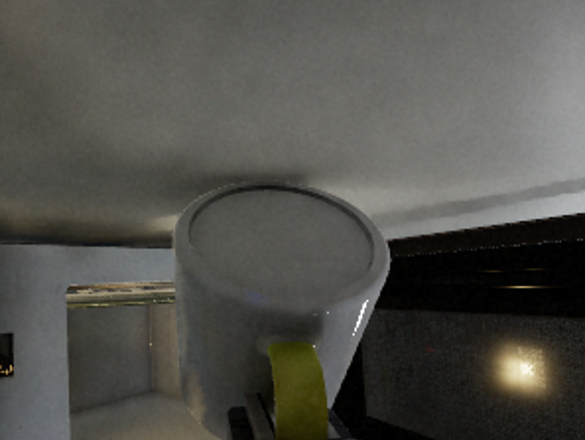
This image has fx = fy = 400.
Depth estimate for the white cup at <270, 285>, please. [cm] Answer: roughly 13.5 cm
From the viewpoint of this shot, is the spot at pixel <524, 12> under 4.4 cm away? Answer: no
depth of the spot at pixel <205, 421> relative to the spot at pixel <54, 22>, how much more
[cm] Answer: roughly 10.9 cm
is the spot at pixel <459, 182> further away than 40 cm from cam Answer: no
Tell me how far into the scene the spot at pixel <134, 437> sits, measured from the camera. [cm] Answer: roughly 39.8 cm
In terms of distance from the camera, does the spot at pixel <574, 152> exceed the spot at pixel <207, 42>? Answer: yes
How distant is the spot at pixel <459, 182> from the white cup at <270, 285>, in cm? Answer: roughly 14.6 cm
